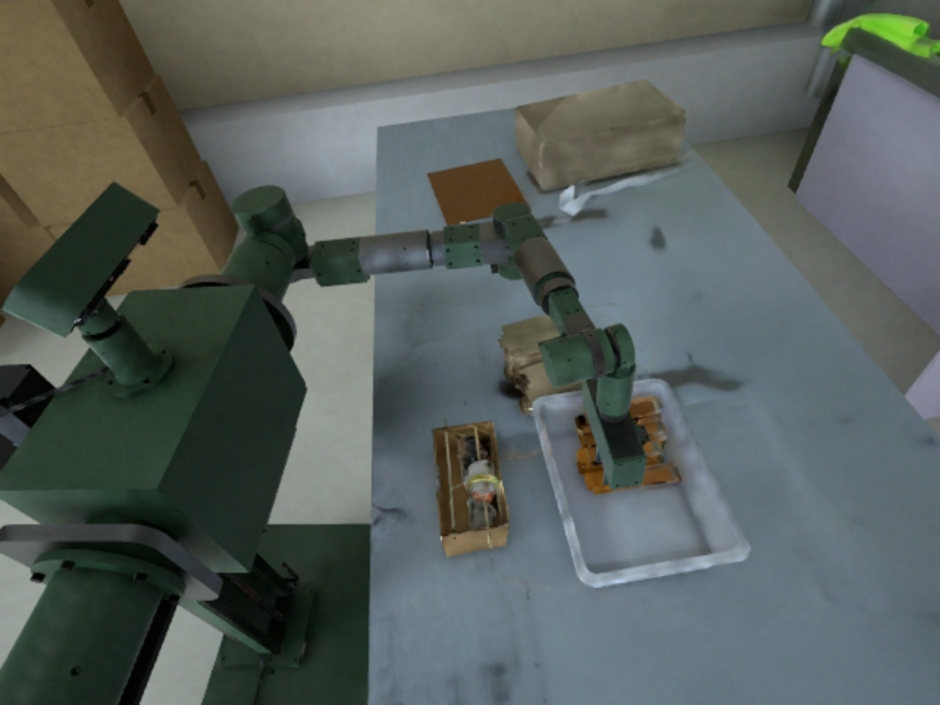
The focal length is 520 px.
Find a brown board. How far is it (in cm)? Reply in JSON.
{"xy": [464, 194], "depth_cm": 153.4}
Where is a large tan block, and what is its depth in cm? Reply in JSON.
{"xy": [597, 143], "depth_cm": 144.1}
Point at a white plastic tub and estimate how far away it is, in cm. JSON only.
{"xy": [704, 538], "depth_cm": 80.5}
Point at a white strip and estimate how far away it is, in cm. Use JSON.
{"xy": [566, 199], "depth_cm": 145.1}
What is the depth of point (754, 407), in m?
0.960
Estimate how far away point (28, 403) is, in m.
0.519
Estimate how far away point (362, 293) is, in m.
2.433
